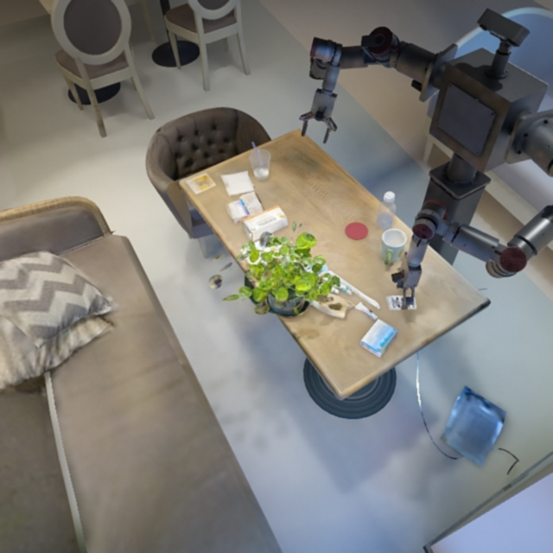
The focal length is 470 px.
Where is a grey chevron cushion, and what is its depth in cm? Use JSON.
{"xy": [48, 291], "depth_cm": 176.5}
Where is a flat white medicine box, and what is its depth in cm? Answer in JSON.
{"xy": [238, 206], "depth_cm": 192.5}
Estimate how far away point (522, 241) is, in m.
1.33
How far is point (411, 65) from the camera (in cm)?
166.9
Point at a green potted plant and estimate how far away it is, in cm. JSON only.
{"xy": [291, 287], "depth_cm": 158.3}
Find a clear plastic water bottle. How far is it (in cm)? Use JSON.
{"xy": [386, 212], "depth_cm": 175.5}
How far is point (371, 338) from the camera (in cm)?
153.1
